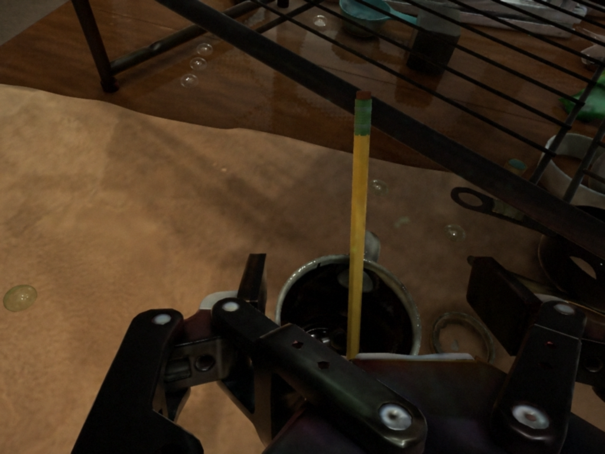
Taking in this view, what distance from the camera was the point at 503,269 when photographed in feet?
0.47

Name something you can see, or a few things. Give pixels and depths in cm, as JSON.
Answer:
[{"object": "thin round ring", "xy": [489, 351], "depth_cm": 27.4}, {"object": "yellow pencil", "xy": [360, 119], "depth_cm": 17.3}, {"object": "dark wire rack", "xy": [501, 181], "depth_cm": 18.2}, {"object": "glass gem", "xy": [457, 235], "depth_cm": 33.1}]

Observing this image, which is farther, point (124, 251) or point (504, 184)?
point (124, 251)

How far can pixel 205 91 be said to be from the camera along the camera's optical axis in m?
0.42

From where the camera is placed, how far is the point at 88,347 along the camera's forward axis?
0.829 feet

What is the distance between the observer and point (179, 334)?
4.10 inches

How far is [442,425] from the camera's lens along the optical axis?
7.7 centimetres

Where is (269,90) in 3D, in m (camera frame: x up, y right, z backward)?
(0.156, -0.038, -0.435)

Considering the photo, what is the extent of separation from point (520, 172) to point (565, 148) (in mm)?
84

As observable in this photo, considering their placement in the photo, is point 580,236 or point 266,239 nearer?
point 580,236

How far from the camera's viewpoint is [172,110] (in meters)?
0.40

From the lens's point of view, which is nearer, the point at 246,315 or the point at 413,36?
the point at 246,315

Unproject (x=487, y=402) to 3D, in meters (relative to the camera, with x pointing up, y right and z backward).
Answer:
(-0.038, 0.040, -0.083)

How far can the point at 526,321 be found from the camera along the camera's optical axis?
0.12 meters

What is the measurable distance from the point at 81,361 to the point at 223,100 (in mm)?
289

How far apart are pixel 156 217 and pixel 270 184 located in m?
0.10

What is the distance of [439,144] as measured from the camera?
19.2 cm

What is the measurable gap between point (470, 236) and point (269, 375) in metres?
0.29
